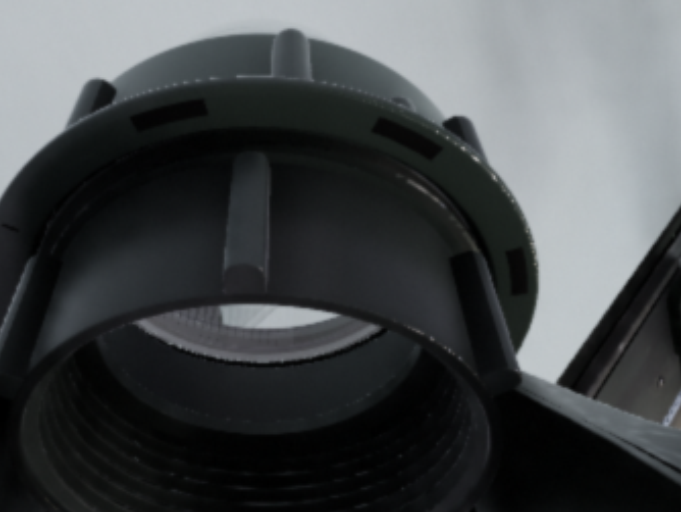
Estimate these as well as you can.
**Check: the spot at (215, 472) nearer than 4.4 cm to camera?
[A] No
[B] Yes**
[A] No

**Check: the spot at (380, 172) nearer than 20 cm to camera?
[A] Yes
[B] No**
[A] Yes

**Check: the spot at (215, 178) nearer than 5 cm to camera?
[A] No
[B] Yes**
[A] No

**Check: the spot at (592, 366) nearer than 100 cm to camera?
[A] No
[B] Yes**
[B] Yes

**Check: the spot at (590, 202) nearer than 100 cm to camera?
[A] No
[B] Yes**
[B] Yes

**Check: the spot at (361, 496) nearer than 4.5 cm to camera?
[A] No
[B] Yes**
[A] No

